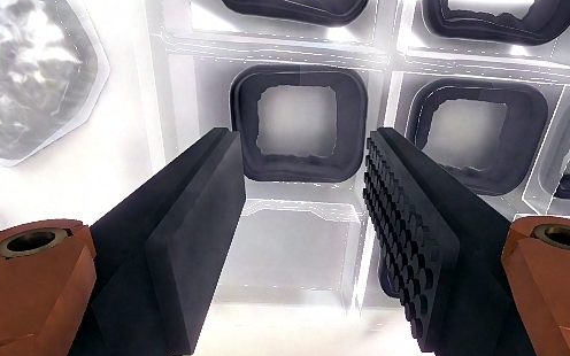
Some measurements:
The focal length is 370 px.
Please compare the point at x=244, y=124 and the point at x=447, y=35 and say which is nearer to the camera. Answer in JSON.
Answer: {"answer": "point at x=447, y=35"}
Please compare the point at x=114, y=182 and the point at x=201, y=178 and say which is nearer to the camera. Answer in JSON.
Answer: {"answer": "point at x=201, y=178"}
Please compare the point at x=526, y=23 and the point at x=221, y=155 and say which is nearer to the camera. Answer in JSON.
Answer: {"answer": "point at x=221, y=155"}
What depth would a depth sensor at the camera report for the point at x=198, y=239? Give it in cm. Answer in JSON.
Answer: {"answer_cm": 6.1}
